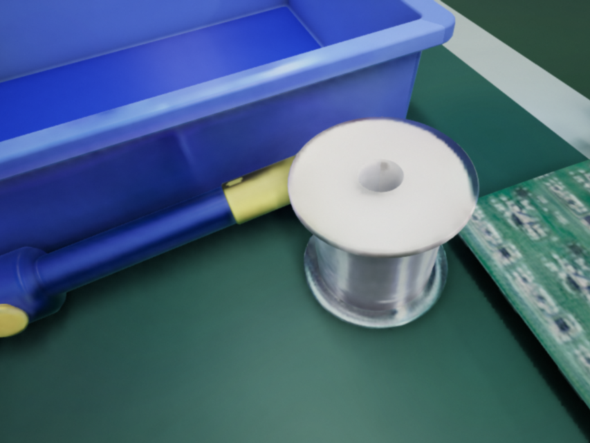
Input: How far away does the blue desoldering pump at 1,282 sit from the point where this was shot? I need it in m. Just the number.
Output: 0.174
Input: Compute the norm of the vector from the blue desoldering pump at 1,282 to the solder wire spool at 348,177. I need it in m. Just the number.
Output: 0.156
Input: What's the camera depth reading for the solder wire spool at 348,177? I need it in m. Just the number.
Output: 0.148
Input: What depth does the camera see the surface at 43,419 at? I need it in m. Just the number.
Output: 0.170
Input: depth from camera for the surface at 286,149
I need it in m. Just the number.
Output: 0.219
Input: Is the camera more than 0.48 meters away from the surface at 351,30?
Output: No.
